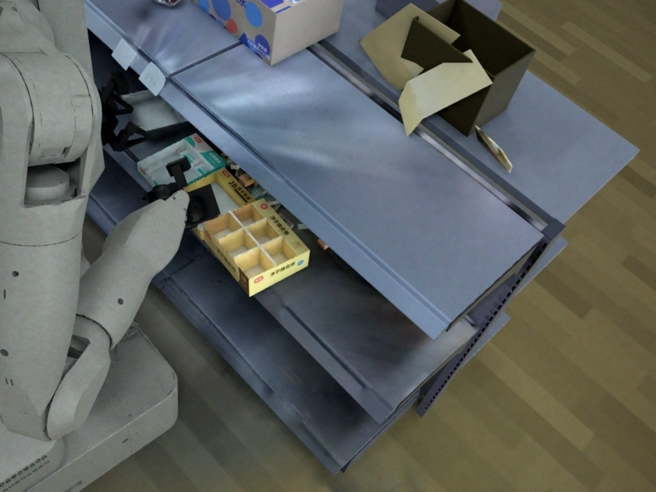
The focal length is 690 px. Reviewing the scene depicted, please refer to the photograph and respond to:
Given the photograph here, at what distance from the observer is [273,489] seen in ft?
5.608

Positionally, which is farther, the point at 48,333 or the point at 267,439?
the point at 267,439

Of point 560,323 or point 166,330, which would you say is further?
point 560,323

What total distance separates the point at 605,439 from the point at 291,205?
1.293 metres

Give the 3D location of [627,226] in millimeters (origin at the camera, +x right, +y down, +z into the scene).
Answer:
(1072, -70, 2464)

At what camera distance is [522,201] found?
130.0 centimetres

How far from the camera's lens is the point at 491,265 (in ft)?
3.857

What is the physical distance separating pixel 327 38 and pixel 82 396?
892mm

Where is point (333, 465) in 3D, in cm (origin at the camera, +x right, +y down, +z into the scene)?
(1.3, 52.4, 164.3)

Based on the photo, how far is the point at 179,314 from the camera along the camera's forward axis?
6.390 ft

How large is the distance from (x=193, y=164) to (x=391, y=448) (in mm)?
900

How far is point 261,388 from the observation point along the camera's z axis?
1.730 meters

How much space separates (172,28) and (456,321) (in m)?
0.815

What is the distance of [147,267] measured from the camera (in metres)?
1.134

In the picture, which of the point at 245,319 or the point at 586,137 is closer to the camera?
the point at 586,137

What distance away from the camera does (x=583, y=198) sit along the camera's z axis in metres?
1.311

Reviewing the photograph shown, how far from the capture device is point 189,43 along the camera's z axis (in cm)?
137.3
